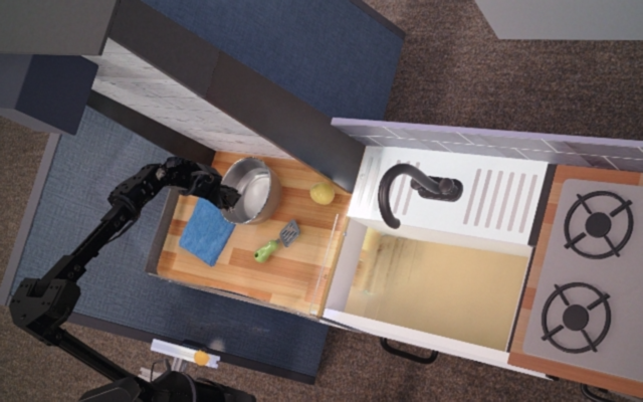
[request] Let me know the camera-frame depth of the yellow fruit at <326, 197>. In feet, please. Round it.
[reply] In camera coordinates, the yellow fruit at <326, 197> has a depth of 5 ft.
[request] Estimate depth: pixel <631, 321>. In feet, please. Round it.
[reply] The z-distance from the camera to pixel <631, 321> is 4 ft.
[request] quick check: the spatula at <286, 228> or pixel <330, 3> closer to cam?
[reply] Of pixel <330, 3> and the spatula at <286, 228>, the one nearer the lens is the spatula at <286, 228>.
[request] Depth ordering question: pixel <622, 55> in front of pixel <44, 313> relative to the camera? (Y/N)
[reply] N
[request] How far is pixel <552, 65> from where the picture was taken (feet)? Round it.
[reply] The distance from the camera to pixel <552, 65> is 7 ft.
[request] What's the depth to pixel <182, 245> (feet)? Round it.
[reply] Pixel <182, 245> sits 6 ft from the camera.
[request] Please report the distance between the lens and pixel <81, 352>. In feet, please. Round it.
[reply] In this image, the depth of pixel <81, 352> is roughly 4 ft.
